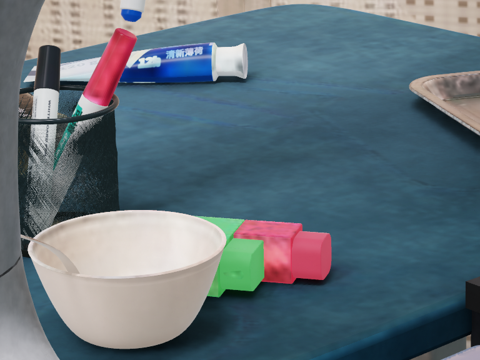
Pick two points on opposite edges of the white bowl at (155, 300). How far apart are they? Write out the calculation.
Actual size ≈ 10.0 cm
Edge pixels: (40, 279), (213, 279)
Size in the image = 213 - 40 = 173 px
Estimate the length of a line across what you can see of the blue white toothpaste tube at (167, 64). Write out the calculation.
Actual size ≈ 3.1 cm
Edge pixels: (167, 46), (168, 82)
Size in the image = sqrt((168 - 167)^2 + (82 - 46)^2) = 36 px
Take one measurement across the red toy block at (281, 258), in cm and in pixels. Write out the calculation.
Actual size ≈ 4.1 cm
Edge pixels: (280, 283), (284, 222)
Size in the image = sqrt((284 - 280)^2 + (283 - 222)^2) = 61 px
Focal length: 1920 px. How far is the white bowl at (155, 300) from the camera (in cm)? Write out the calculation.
Depth = focal length * actual size / size in the image = 1920 * 10.0 / 173 = 111.0 cm
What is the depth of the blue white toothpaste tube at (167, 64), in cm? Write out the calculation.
Depth = focal length * actual size / size in the image = 1920 * 3.1 / 36 = 165.3 cm
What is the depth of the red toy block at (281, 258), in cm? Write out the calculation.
Depth = focal length * actual size / size in the image = 1920 * 4.1 / 61 = 129.0 cm
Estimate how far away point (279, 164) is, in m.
1.459
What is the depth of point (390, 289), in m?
1.201
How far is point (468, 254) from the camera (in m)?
1.257
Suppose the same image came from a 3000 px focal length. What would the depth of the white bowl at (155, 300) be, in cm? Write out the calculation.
Depth = focal length * actual size / size in the image = 3000 * 10.0 / 173 = 173.4 cm
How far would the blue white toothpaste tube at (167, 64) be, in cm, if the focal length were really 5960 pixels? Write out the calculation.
Depth = focal length * actual size / size in the image = 5960 * 3.1 / 36 = 513.2 cm
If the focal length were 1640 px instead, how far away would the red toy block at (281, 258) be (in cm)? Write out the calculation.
Depth = focal length * actual size / size in the image = 1640 * 4.1 / 61 = 110.2 cm
